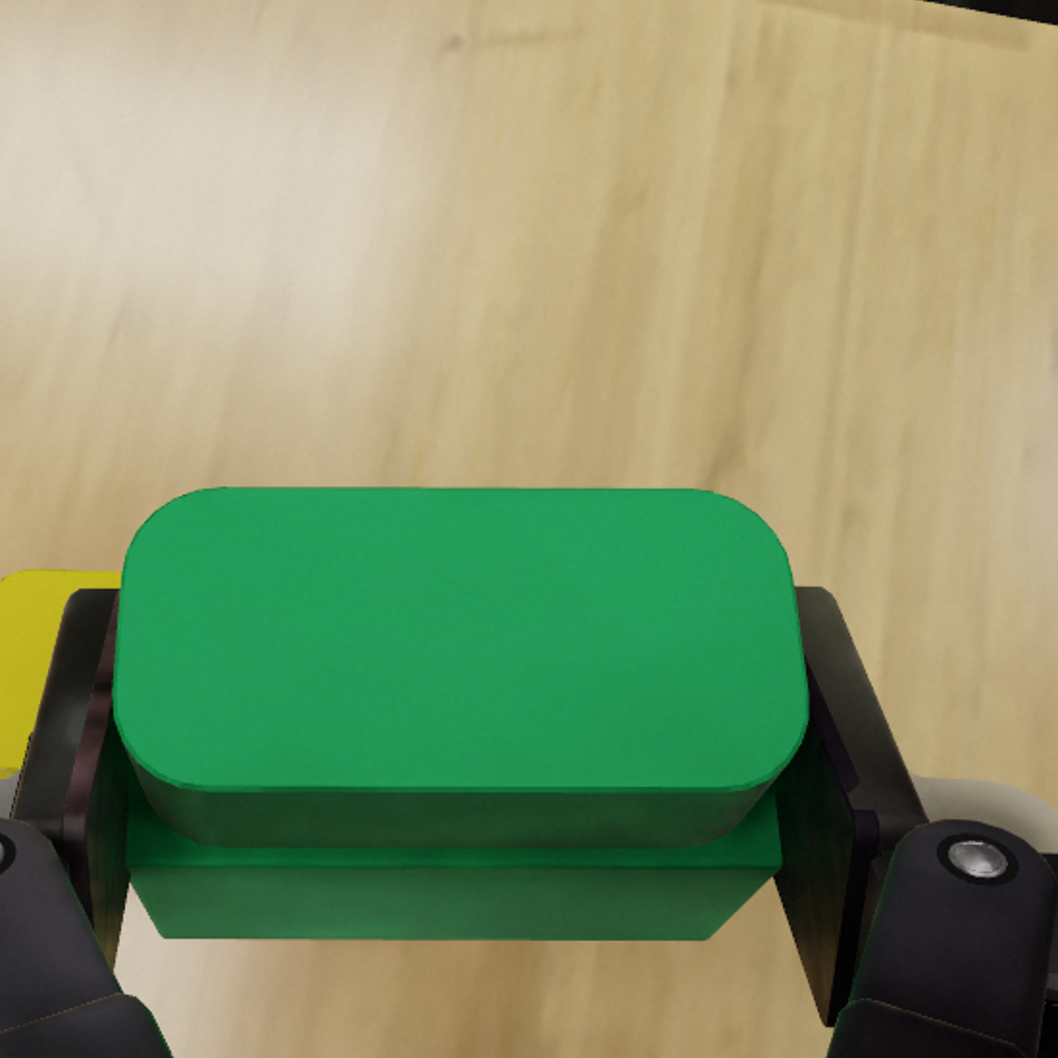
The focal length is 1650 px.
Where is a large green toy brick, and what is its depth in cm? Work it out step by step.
Position in the image: (633, 689)
Opposite edges: (113, 713), (807, 713)
Apparent size = 807 - 113 = 694 px
True size ≈ 5.9 cm
Depth = focal length · true size / apparent size = 1650 · 5.9 / 694 = 14.0 cm
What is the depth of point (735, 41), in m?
0.421
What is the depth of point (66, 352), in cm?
38.7
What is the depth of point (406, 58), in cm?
41.7
